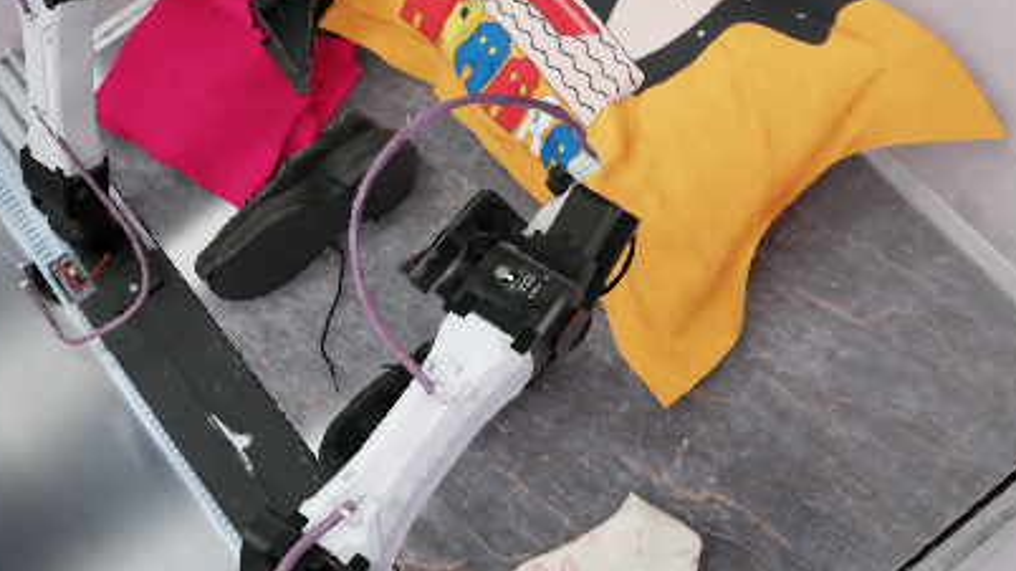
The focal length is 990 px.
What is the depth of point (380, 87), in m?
1.23
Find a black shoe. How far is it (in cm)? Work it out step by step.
Pixel: (302, 231)
Edge pixels: (245, 204), (305, 267)
Apparent size = √((305 − 245)² + (267 − 204)²) = 87 px
True size ≈ 10.1 cm
Distance = focal length × true size ÷ apparent size = 990 × 10.1 ÷ 87 = 114.9 cm
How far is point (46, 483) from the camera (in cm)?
111.5
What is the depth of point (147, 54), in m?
1.21
